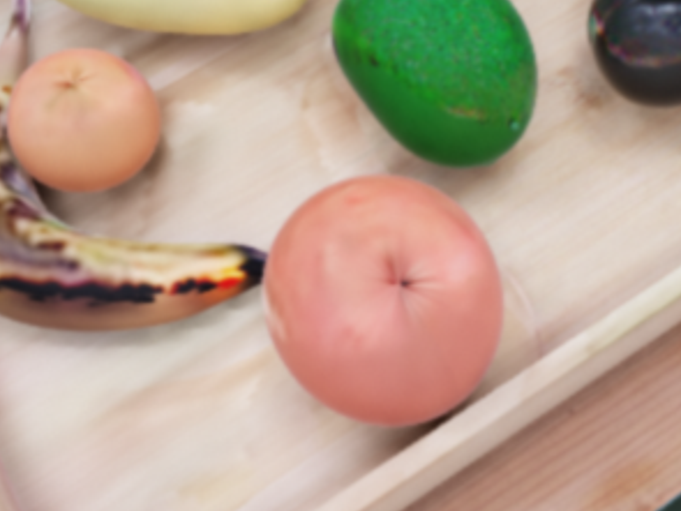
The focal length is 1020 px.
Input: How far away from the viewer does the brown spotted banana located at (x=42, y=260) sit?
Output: 13.9 inches
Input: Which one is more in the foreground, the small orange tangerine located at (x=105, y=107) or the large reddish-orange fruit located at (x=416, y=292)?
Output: The large reddish-orange fruit
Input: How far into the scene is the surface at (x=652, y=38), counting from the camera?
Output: 13.1 inches
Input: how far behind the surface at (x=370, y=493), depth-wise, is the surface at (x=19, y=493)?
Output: 1.9 inches
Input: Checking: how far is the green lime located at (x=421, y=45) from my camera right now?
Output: 13.1 inches
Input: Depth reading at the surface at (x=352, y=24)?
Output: 13.7 inches
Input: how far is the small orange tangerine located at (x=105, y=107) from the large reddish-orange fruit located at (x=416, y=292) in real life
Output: 5.6 inches
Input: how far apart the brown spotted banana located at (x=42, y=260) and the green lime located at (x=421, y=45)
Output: 5.8 inches
